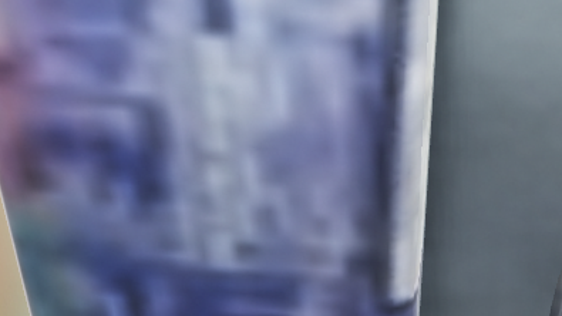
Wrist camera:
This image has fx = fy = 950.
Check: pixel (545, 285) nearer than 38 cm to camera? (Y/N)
Y.
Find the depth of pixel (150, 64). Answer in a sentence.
The distance between the lens and pixel (150, 64) is 14 cm.
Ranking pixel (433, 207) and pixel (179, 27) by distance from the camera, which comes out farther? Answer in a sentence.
Of pixel (433, 207) and pixel (179, 27), the more remote from the camera is pixel (433, 207).
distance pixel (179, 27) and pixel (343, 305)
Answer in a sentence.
From pixel (179, 27) to pixel (343, 305) it is 6 cm.
